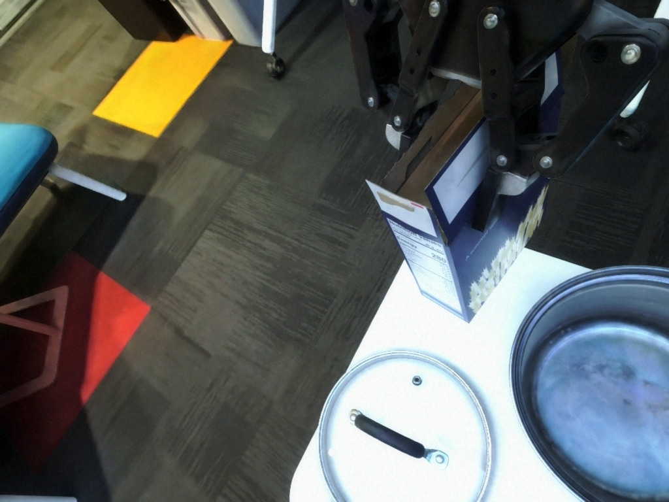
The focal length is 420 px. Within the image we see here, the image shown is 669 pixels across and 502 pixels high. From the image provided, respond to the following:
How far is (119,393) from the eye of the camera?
1343 mm

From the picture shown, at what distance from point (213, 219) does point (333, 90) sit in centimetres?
67.3

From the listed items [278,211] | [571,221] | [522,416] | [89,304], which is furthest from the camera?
[89,304]

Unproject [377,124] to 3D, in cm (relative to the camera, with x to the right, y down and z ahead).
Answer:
(14.9, -43.9, 146.1)

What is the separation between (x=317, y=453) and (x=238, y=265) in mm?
1026

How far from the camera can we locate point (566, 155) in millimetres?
166

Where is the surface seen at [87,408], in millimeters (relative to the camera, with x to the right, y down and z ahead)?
(-800, 510, 1362)

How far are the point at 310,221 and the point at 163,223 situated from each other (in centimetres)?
63.8

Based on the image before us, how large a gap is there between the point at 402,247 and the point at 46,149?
63.82 inches

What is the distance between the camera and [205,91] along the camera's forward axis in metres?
1.935

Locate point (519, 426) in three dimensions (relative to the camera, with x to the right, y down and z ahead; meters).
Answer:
(0.167, 0.159, 0.381)

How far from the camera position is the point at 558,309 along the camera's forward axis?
349 mm

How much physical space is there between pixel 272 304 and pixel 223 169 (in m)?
0.651

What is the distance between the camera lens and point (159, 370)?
4.354 feet

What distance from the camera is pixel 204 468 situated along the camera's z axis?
112.9 cm

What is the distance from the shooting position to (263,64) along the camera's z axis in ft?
6.125

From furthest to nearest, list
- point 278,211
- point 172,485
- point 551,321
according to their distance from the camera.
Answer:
point 278,211
point 172,485
point 551,321

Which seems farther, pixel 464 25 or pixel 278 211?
pixel 278 211

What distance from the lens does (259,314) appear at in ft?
4.217

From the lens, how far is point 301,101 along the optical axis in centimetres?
166.1

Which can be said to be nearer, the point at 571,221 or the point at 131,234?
the point at 571,221

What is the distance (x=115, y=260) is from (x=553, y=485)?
5.438 feet

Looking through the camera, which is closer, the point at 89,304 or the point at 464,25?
the point at 464,25
